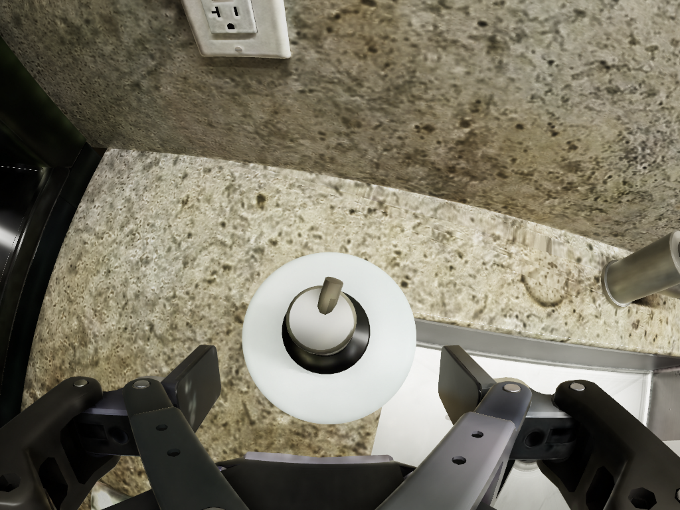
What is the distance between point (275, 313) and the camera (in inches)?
4.49

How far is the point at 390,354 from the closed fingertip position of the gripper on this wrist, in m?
0.034

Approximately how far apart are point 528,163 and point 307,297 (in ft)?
0.796

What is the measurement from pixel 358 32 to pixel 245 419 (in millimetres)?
302

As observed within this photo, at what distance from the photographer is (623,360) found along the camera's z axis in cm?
34.1

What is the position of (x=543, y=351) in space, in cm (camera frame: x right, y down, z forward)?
(25.0, 11.9, 35.1)

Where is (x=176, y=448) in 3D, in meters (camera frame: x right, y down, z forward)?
(-0.029, 0.034, 0.047)

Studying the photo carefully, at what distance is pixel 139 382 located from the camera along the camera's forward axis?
7.6 cm

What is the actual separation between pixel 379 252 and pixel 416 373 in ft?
0.676

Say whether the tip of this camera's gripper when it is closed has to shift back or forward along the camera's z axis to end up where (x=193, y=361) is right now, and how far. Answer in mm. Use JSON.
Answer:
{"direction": "back", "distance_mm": 34}

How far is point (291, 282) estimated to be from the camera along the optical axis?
118mm

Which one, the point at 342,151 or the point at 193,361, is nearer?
the point at 193,361

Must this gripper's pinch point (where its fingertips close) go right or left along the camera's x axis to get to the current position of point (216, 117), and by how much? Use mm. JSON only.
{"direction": "left", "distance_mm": 108}

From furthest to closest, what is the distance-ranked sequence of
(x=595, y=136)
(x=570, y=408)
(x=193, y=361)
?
(x=595, y=136)
(x=193, y=361)
(x=570, y=408)

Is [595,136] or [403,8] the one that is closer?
[403,8]

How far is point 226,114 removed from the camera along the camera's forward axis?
26.8cm

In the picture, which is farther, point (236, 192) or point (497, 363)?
point (497, 363)

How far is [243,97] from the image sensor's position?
0.802 feet

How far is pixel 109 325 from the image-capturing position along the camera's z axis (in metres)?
0.283

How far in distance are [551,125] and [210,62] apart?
0.251m

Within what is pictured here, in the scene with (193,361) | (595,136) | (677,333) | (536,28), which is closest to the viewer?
(193,361)

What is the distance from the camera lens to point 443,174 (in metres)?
0.288

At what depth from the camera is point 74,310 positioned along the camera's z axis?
286mm

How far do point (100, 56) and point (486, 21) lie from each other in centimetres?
29.6

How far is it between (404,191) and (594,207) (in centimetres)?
19.6

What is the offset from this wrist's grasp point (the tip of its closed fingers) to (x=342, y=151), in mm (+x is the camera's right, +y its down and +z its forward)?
(7, -136, 155)

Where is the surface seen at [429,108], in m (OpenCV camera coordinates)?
(0.064, -0.104, 0.217)
